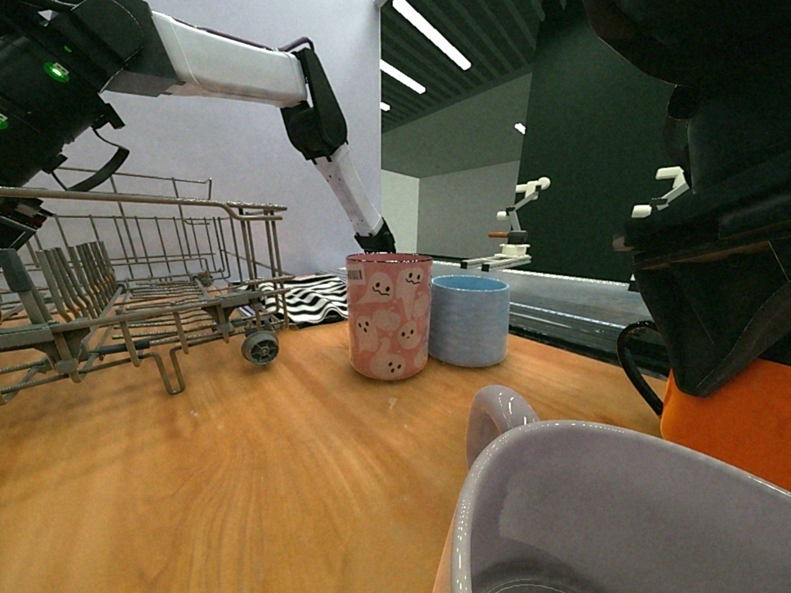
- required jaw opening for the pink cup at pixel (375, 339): 8.1 centimeters.
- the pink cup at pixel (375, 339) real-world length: 14.2 centimeters.
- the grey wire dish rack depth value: 15.8 centimeters.
